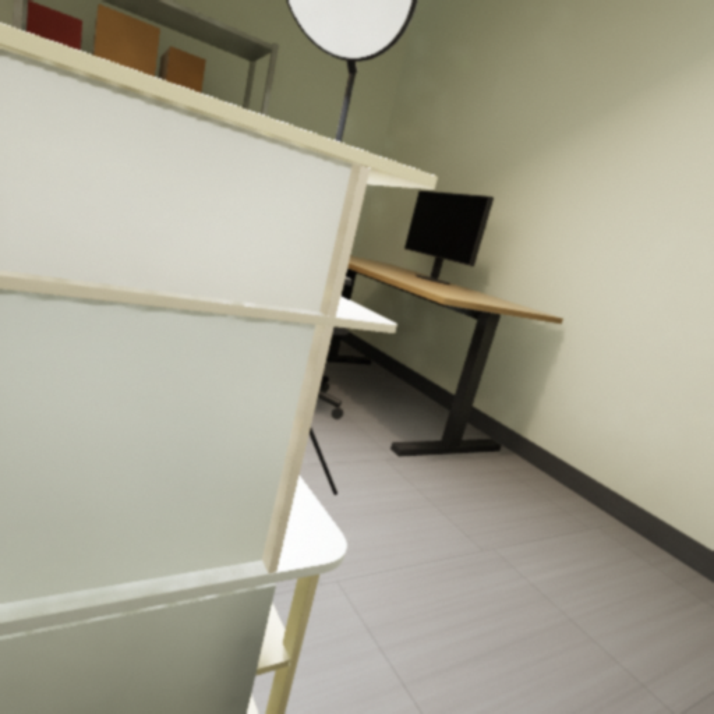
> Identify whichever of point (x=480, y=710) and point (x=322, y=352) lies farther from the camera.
point (x=480, y=710)
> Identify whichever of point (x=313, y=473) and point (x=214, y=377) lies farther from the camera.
point (x=313, y=473)
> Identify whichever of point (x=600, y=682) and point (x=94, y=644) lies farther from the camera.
point (x=600, y=682)
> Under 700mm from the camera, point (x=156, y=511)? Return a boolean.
true
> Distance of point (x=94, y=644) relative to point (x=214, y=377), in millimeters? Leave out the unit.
245
